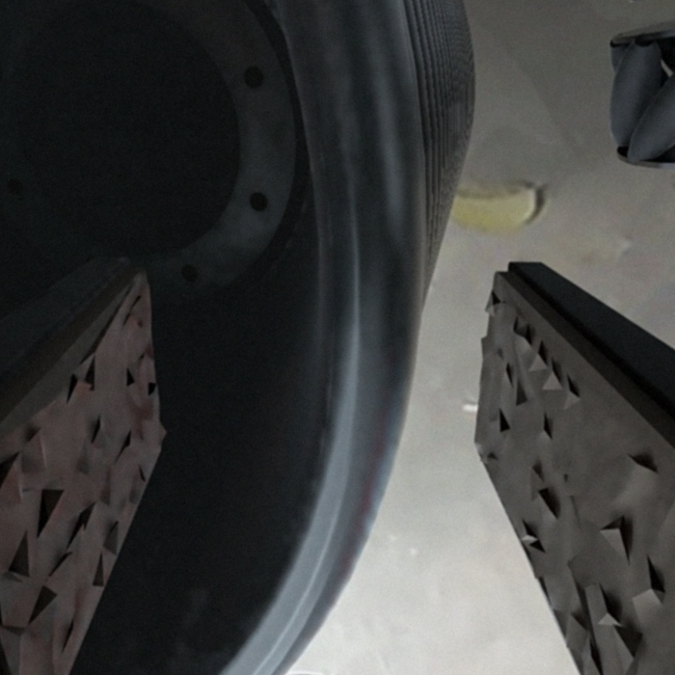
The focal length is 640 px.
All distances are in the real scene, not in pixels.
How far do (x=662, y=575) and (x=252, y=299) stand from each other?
251 millimetres

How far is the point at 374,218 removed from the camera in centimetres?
7.8

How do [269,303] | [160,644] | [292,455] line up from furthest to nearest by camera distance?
[269,303], [160,644], [292,455]

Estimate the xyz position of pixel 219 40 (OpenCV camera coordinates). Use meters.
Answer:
(-0.047, -0.119, 0.257)

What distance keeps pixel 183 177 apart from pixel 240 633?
204mm

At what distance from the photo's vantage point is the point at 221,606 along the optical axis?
5.30 inches

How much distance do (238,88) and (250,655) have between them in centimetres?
21.8

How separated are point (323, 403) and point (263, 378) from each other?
4.49 inches

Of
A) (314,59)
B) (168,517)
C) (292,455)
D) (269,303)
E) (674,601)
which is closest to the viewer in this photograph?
(674,601)

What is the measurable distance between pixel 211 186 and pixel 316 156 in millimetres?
204

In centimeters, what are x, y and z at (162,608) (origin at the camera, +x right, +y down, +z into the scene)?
(-4.4, 6.8, 16.2)

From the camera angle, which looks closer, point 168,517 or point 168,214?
point 168,517

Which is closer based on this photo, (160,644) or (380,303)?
(380,303)

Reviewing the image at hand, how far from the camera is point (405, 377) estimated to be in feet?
0.297

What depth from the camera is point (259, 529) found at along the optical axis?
134mm

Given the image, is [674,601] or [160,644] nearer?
[674,601]

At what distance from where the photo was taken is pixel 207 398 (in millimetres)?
243

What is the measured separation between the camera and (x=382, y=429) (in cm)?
9.1

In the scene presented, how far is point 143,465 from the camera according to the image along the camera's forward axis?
7.3 cm

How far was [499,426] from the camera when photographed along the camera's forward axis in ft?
0.239

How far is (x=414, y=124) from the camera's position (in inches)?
3.21

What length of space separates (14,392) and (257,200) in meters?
0.243

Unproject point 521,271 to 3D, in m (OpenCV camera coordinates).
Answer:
(0.021, -0.008, 0.074)
